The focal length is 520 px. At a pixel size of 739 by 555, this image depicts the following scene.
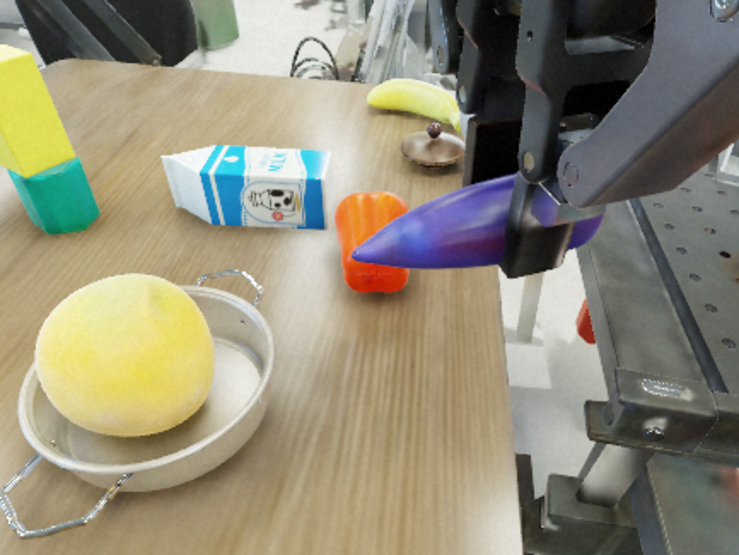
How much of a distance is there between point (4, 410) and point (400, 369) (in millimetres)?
181

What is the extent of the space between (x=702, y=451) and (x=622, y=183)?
0.426 feet

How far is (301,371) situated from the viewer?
0.27 m

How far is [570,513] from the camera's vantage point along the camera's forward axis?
215 mm

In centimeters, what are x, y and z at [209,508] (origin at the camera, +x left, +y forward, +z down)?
(6.3, 21.1, 9.3)

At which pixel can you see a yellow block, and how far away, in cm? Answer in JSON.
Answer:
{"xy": [23, 146], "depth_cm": 32.2}

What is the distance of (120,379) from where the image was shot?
19.9 centimetres

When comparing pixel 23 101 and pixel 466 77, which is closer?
pixel 466 77

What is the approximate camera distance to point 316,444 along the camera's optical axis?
0.762 feet

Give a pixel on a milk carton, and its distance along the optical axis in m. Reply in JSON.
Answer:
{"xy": [277, 186], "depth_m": 0.340}

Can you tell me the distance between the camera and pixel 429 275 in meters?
0.32

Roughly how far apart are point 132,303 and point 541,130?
15.8 cm

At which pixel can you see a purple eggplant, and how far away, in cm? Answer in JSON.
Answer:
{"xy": [454, 234], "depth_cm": 15.9}

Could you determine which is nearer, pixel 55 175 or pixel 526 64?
pixel 526 64

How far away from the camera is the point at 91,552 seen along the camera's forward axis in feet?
0.66

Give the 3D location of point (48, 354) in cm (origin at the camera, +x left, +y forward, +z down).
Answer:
(11.4, 20.0, 2.8)

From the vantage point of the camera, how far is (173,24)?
1.59m

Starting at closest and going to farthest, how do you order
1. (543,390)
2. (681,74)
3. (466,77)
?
(681,74) → (466,77) → (543,390)

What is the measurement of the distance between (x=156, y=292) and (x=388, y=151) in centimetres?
28.5

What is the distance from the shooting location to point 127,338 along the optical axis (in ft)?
0.65

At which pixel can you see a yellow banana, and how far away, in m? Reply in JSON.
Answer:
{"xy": [383, 96], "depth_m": 0.499}
